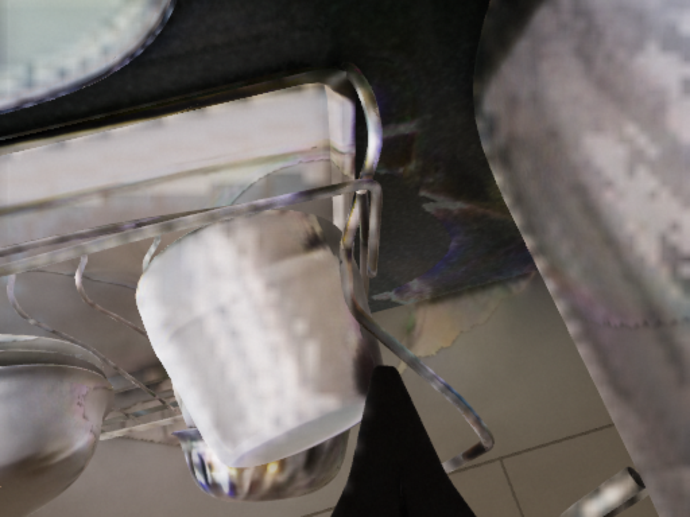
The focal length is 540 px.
The left-right offset of the metal dish rack at <132, 232> with respect to the end effector is 3.8 in left.
The TCP must translate sideways to align with the white cup at <260, 395>, by 1.8 in left.
Horizontally, the spot at <173, 102> is offset from the gripper to the left.
